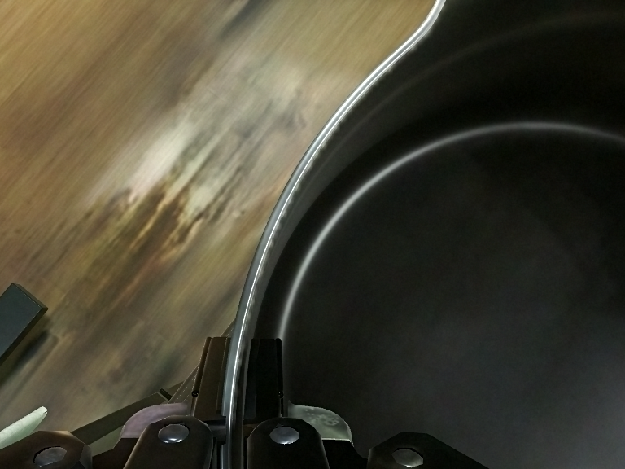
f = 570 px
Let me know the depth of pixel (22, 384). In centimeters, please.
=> roughly 102.2 cm
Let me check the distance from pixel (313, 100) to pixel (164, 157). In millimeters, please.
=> roughly 318 mm
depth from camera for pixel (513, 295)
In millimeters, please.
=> roughly 199 mm
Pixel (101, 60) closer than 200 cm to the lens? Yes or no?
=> yes
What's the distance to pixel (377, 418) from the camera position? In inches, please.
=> roughly 7.4 in
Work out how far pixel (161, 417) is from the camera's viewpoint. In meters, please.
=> roughly 0.104 m
